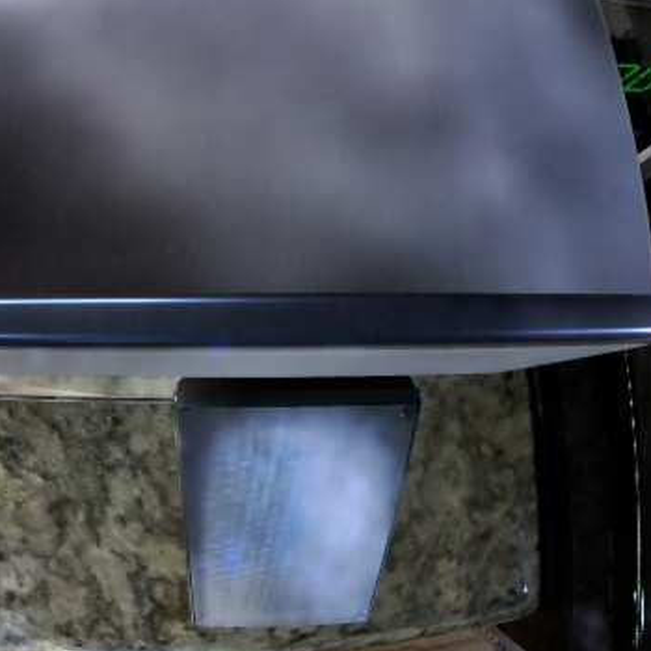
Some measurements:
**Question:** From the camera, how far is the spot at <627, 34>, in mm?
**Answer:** 87

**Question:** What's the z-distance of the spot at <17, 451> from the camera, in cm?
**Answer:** 29.4

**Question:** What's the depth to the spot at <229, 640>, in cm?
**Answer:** 29.7

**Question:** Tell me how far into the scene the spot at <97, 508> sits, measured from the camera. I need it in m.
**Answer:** 0.296

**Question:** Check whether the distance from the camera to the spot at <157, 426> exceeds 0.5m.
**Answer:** No.

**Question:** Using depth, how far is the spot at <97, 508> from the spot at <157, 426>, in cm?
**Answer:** 5.5

